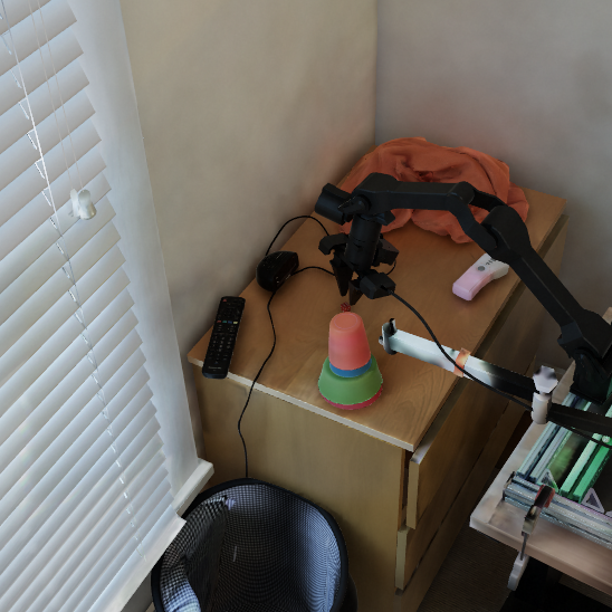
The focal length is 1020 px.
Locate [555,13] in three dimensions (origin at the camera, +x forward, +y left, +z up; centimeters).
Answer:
(210.6, -50.9, 59.5)

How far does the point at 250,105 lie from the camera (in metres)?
1.931

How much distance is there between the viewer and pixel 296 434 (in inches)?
77.14

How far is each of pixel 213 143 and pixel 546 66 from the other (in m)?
0.787

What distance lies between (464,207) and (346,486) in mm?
604

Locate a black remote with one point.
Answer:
[220,369]

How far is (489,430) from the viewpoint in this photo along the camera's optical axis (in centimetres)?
239.5

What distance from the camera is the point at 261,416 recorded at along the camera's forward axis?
1.979m

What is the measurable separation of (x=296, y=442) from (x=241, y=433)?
13.8cm

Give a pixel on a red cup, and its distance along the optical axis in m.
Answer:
[357, 354], 1.809 m

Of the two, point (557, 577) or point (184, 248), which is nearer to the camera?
point (184, 248)

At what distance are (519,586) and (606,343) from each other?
72.2cm

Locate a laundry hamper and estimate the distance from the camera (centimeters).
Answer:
(232, 598), 237.5 centimeters

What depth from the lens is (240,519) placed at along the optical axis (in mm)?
2173

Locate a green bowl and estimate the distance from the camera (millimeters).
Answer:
(367,383), 1843 millimeters

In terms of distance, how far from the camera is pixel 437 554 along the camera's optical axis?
2.338m

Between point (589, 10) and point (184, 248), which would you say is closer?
point (184, 248)

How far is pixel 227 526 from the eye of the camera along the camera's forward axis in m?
2.177

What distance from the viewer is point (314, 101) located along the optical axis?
2.172 metres

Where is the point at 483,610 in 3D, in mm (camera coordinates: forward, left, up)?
(2392, -417, -717)
